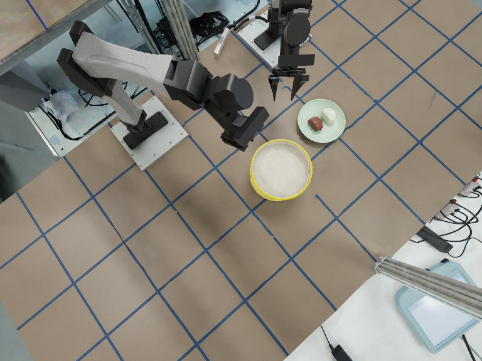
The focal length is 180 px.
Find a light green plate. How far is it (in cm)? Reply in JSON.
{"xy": [304, 116], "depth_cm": 80.3}
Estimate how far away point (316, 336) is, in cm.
74.6
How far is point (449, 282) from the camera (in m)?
0.48
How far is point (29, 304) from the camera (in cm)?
72.0
